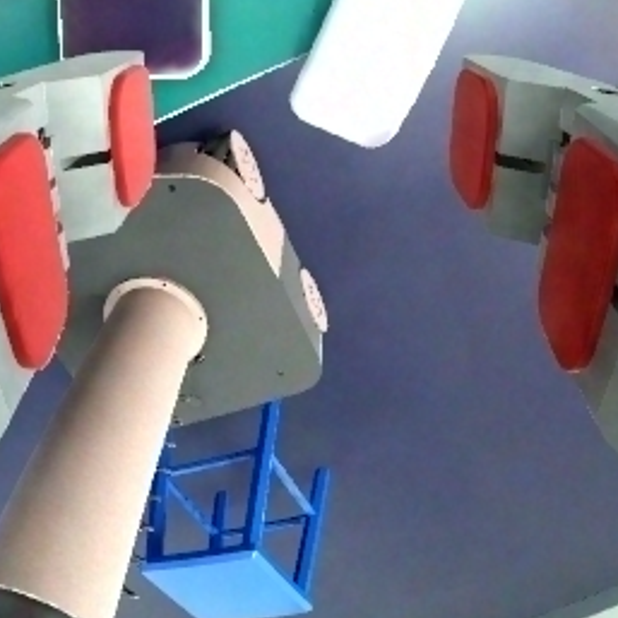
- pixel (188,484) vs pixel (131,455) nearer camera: Pixel (131,455).
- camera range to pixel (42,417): 1.48m.
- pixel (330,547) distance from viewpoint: 1.77m.
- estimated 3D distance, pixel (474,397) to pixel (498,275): 0.37m.
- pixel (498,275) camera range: 1.20m.
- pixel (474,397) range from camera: 1.40m.
